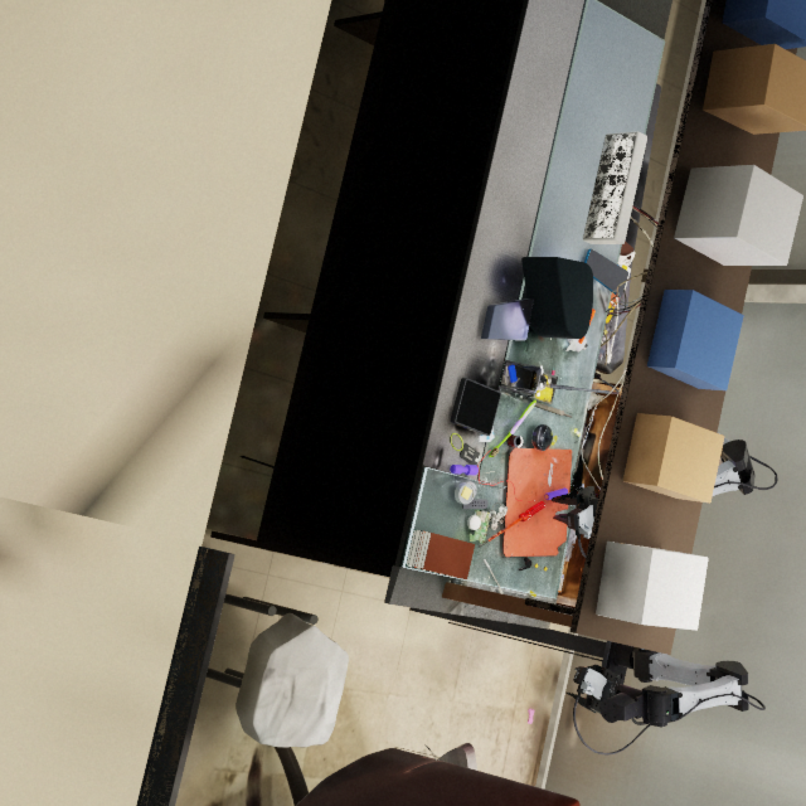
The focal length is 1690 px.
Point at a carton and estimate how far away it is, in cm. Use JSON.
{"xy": [669, 450], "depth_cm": 349.2}
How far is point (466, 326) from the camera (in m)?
4.039
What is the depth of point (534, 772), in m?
5.397
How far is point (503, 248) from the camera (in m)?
4.099
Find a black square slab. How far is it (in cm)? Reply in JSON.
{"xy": [475, 398], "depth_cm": 404.6}
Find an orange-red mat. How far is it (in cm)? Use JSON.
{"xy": [528, 481], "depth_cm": 417.9}
